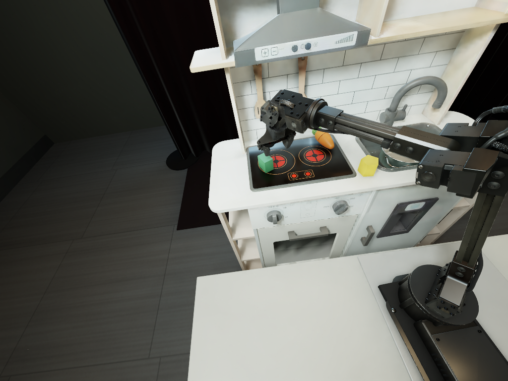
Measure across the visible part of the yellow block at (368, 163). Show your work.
Real size ≈ 5.4 cm
Endpoints: (364, 176), (371, 155)
Apparent size = √((371 − 364)² + (176 − 155)²) = 22 px
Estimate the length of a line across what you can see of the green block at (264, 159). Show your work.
Real size ≈ 5.2 cm
Endpoints: (261, 153), (269, 171)
Apparent size = √((269 − 261)² + (171 − 153)²) = 20 px
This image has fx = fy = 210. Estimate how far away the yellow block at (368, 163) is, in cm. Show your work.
Distance from the camera = focal length × real size / apparent size = 210 × 5.4 / 22 = 51.5 cm
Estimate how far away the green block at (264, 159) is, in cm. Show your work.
Distance from the camera = focal length × real size / apparent size = 210 × 5.2 / 20 = 54.6 cm
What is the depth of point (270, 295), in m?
0.491
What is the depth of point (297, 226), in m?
0.630
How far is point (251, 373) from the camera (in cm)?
40.4
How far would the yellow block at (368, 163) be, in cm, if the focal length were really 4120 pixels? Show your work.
Distance from the camera = focal length × real size / apparent size = 4120 × 5.4 / 22 = 1011.3 cm
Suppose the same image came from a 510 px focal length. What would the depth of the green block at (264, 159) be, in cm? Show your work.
Distance from the camera = focal length × real size / apparent size = 510 × 5.2 / 20 = 132.6 cm
